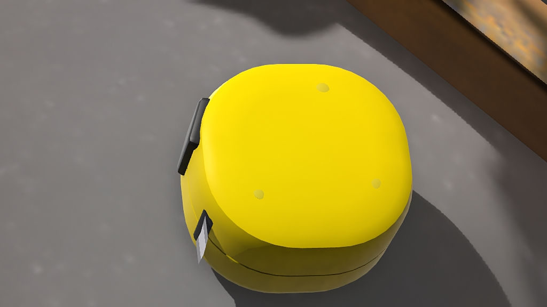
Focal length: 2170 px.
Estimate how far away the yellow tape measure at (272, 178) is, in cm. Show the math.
Physical size ≈ 6.5 cm
Endpoints: (180, 178), (412, 178)
Size in the image = 412 − 180 = 232 px
Distance = focal length × physical size / size in the image = 2170 × 6.5 / 232 = 60.8 cm
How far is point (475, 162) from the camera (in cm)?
66.1
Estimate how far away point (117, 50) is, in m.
0.665
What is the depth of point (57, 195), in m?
0.631
